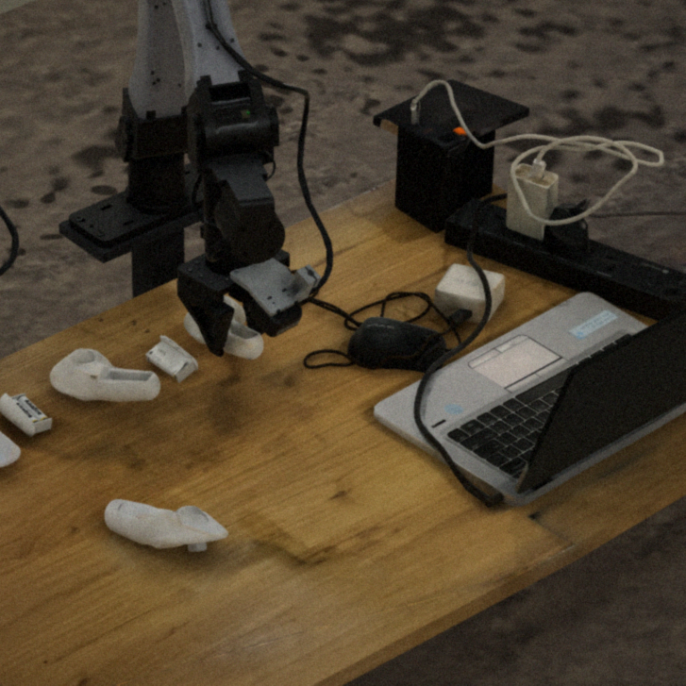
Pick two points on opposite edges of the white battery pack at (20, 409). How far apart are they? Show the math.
Actual size ≈ 5.6 cm
Edge pixels: (3, 393), (42, 431)
Size in pixels = sqrt((42 - 3)^2 + (431 - 393)^2) = 54 px
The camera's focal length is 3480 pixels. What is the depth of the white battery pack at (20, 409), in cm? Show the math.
Depth = focal length * actual size / size in pixels = 3480 * 5.6 / 54 = 360.9 cm
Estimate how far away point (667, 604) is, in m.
3.59
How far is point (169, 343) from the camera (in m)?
3.58
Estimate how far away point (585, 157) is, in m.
4.32
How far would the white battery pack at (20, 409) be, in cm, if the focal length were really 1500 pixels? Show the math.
Depth = focal length * actual size / size in pixels = 1500 * 5.6 / 54 = 155.6 cm
